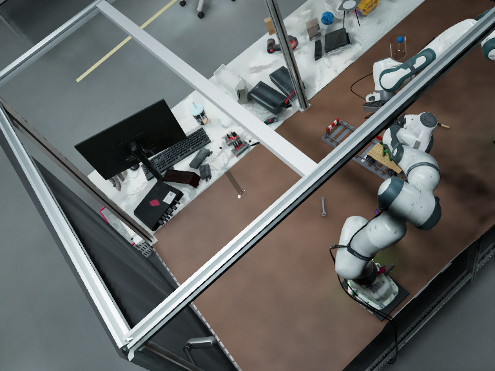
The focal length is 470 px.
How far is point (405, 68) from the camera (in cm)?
190.3
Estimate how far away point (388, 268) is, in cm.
198.1
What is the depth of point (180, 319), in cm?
184.4
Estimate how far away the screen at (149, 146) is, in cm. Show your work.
True span ≈ 54.5 cm
Opposite edges: (99, 173), (182, 129)
Span in pixels = √((182 - 99)² + (173 - 129)²) = 94 px
Depth = focal length · true span / span in pixels = 470 · 54.5 / 94 = 272.5 cm
